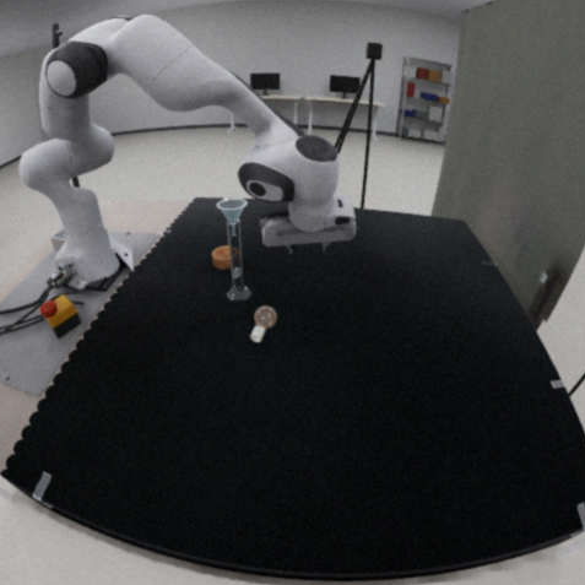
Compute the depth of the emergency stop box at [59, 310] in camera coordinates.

63 cm

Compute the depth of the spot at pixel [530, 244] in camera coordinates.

88 cm

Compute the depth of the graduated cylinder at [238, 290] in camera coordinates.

78 cm

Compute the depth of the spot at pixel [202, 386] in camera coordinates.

58 cm

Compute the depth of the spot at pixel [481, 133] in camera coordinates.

117 cm

